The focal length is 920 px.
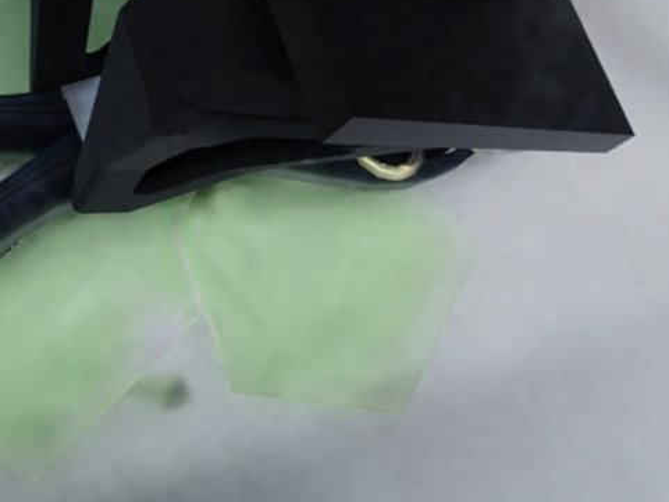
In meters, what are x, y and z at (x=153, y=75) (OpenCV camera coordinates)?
(-0.025, -0.024, 0.126)

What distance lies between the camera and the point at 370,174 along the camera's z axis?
21.3 cm

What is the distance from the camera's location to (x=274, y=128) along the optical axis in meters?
0.138

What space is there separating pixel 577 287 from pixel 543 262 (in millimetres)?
12

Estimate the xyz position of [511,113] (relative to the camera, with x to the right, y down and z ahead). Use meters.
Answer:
(0.024, -0.019, 0.123)

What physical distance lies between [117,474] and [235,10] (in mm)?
123

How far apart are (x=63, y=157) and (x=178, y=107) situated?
0.072 metres

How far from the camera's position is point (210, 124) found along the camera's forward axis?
129 millimetres

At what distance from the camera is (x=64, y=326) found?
21.3 centimetres

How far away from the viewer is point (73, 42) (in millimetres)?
182

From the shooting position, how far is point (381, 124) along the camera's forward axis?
0.344ft

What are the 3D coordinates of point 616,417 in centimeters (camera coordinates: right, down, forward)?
(7.4, 4.3, 23.9)

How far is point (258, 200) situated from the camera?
0.234 m

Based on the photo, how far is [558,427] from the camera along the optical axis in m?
0.234

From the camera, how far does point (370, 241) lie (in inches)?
9.33
